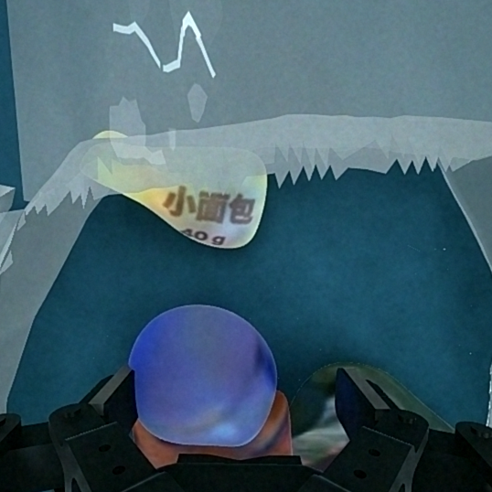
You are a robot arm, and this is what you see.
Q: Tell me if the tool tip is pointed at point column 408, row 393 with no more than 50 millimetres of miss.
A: no
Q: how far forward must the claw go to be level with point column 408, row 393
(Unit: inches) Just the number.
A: 0.4
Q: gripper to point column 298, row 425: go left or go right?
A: right
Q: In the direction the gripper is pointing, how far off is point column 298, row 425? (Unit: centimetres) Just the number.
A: 1.1
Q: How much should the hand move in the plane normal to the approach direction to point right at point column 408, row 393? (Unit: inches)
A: 3.3 to the right; 0.5 down
